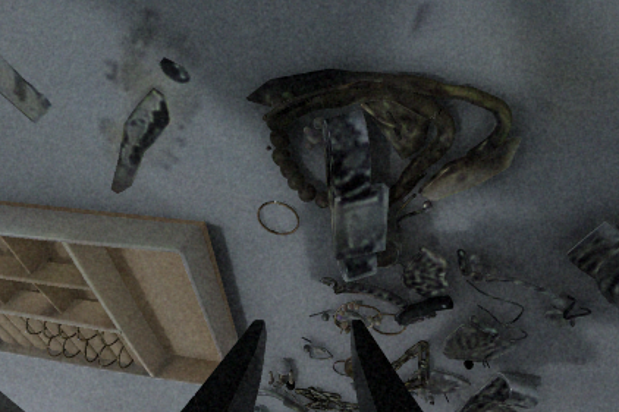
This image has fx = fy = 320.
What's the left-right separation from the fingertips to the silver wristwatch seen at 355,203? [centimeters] right: 1.9
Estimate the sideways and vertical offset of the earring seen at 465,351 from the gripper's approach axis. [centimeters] right: 9.6, then down: 8.4
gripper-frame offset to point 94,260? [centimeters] left: 13.0, then down: 2.6, then forward: 6.2
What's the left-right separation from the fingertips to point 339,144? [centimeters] right: 1.2
